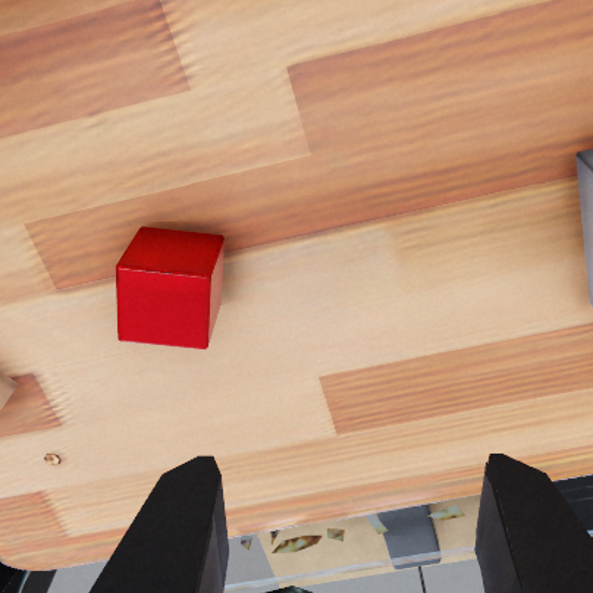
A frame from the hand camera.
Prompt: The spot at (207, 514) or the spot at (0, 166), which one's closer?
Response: The spot at (207, 514)

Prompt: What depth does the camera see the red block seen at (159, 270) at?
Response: 20.9 centimeters

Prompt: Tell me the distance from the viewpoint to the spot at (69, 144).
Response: 22.0 centimeters

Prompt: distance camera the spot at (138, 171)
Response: 22.3 centimeters

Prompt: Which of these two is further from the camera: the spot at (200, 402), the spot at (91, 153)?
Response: The spot at (200, 402)

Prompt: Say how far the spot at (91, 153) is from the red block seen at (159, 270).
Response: 4.9 centimeters

